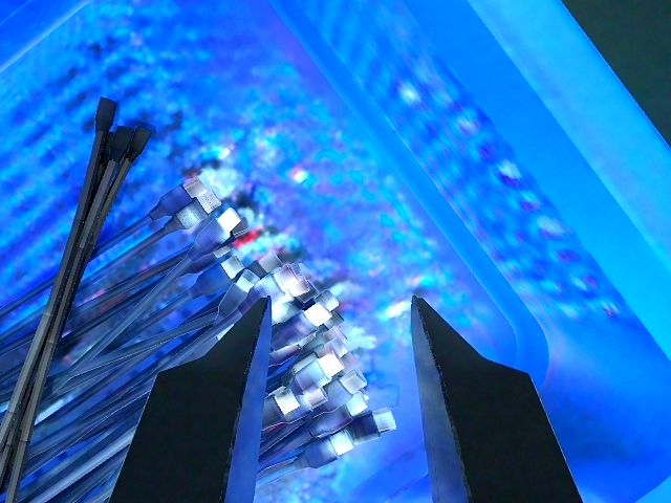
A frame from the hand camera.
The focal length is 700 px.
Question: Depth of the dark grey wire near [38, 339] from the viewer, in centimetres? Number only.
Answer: 29.1

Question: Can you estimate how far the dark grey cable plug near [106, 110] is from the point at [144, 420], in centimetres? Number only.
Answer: 25.1

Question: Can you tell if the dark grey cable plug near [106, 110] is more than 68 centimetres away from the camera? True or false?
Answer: false

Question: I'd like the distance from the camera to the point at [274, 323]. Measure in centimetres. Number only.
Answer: 29.1

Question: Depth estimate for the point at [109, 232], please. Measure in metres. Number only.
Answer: 0.319

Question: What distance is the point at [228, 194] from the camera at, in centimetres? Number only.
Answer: 31.6

